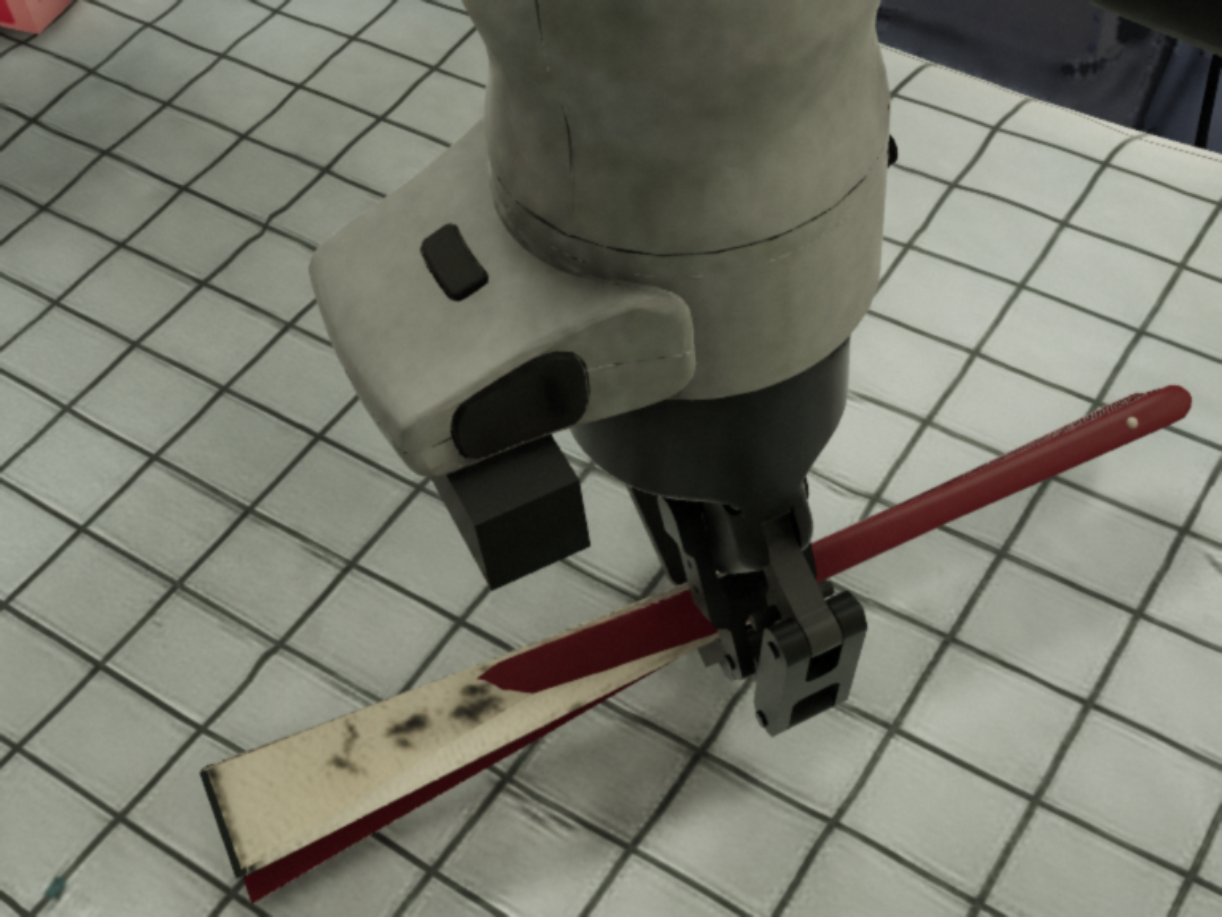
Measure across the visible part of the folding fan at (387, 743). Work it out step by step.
True size: about 13.9 cm
Edges: (223, 838), (643, 598)
Size in the image = sqrt((643 - 223)^2 + (838 - 598)^2) = 484 px
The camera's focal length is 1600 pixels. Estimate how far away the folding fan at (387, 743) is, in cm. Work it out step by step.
Distance = focal length * true size / size in the image = 1600 * 13.9 / 484 = 46.0 cm
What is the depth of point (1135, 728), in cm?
49.4
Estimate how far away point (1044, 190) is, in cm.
64.2
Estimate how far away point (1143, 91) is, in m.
0.893
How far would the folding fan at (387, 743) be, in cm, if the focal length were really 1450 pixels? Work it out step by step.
Distance = focal length * true size / size in the image = 1450 * 13.9 / 484 = 41.6 cm
